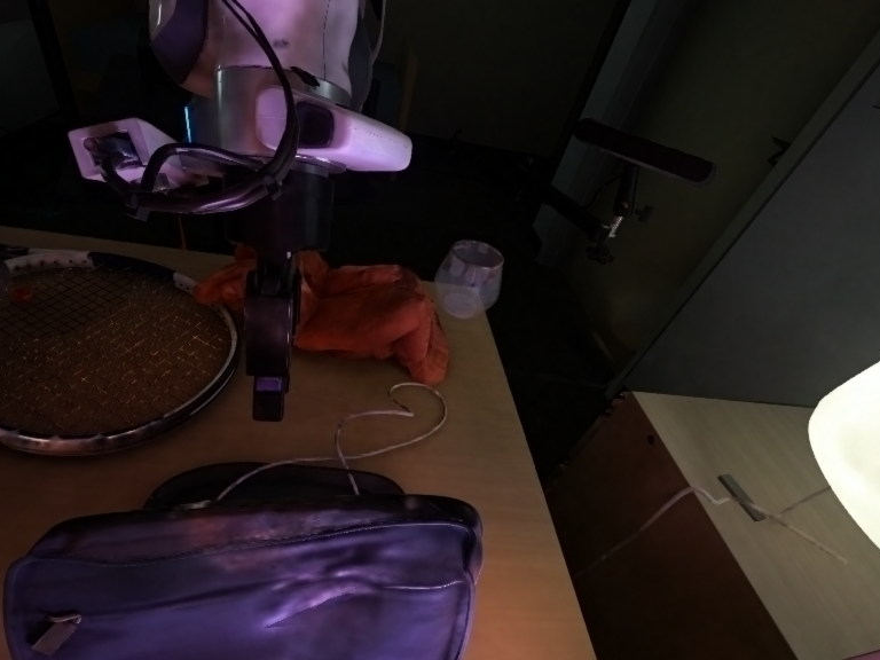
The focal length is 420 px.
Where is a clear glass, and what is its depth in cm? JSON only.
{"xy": [472, 265], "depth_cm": 57.7}
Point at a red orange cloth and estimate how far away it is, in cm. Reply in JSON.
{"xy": [391, 309], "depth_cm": 47.1}
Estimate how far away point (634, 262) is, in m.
1.832
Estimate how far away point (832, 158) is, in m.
1.017
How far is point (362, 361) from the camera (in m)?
0.548
